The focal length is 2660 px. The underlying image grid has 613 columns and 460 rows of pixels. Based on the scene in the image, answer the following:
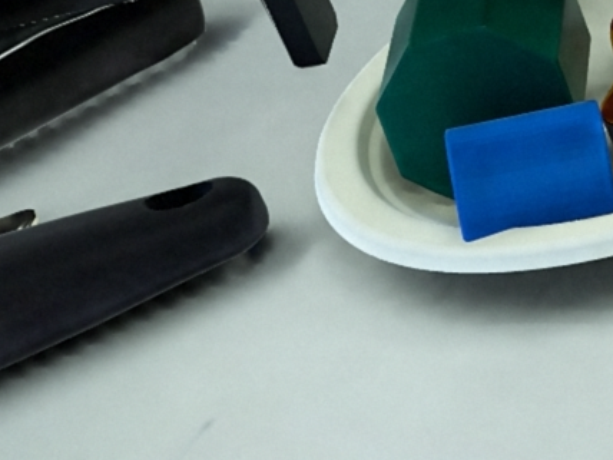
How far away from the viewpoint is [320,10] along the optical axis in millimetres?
535

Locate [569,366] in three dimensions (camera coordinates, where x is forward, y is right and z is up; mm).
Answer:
(465, 46, -24)

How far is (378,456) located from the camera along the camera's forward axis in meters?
0.466

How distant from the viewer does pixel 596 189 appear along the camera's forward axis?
18.90 inches

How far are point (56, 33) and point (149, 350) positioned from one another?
0.139m

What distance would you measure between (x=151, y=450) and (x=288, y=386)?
0.028 metres

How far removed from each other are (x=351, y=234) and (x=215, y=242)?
0.042 m

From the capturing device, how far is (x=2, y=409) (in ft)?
1.777

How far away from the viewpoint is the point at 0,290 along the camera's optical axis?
1.773ft

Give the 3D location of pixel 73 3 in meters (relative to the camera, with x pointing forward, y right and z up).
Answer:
(0.686, -0.060, 0.058)

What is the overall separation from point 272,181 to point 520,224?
0.110 meters

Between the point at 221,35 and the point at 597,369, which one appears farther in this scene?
the point at 221,35

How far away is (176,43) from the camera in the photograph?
26.08 inches

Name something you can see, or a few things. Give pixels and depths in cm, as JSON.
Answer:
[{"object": "blue half-round block", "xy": [500, 169], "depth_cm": 48.3}]

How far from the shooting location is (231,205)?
54.2 cm

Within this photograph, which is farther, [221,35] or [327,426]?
[221,35]

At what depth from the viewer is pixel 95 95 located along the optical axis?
26.05 inches
